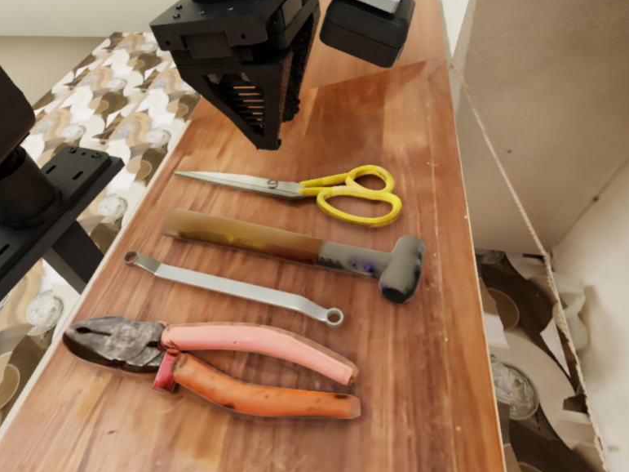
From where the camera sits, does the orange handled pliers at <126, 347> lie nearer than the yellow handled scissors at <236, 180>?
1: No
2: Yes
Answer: 2
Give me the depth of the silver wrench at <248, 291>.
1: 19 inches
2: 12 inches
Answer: 2
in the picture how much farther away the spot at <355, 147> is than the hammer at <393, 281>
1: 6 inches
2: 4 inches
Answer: 1
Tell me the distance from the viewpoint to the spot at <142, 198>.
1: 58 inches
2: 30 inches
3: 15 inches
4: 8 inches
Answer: 3
